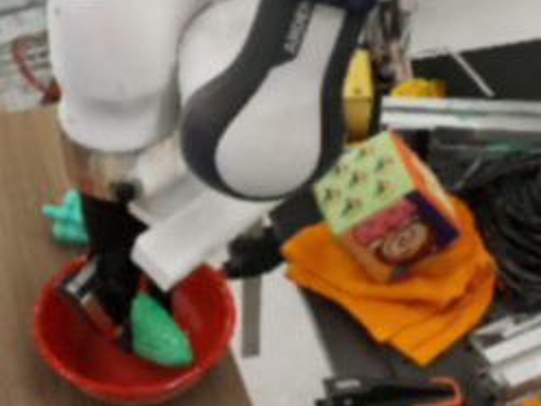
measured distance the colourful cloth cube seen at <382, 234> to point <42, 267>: 29.9 cm
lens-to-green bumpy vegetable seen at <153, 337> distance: 108.7 cm
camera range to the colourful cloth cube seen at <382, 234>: 112.2 cm
